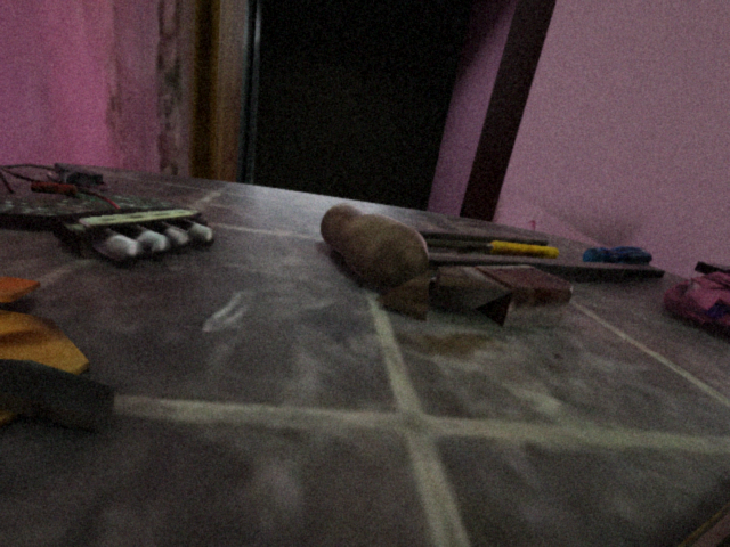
Would you say the rusty block at <520, 308> lies more than 10in from where the camera is? Yes or no? No.
does point <134, 197> sit further than 20in away from the lens
Yes or no? No.
Find the distance between the blue streaked cylinder at <625, 259> and the camera. (in inches) Estimated at 14.0in.
